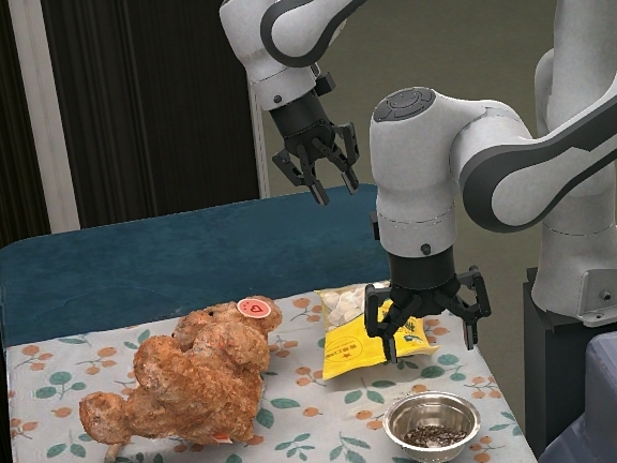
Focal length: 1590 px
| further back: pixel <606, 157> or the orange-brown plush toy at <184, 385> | The orange-brown plush toy at <184, 385> |
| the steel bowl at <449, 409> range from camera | 2.24 metres |
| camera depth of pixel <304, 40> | 2.20 metres |
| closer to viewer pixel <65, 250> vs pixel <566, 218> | Pixel <566, 218> |
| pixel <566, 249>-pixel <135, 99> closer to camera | Pixel <566, 249> |
